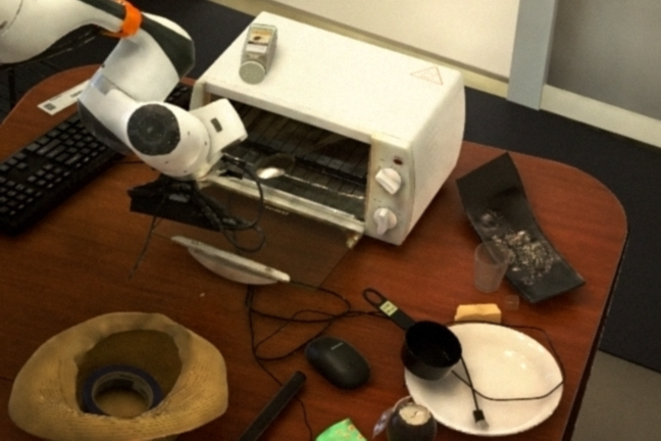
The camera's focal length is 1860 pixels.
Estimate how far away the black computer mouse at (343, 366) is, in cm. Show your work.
Real size ~ 10.0 cm
Endpoints: (315, 338), (363, 386)
Size in the image = sqrt((363 - 315)**2 + (386 - 338)**2) = 68 px
Distance = focal length * real size / size in the image = 1860 * 10.0 / 68 = 273.5 cm
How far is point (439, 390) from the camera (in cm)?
257.3
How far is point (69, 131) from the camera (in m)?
2.968
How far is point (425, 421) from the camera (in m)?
2.450
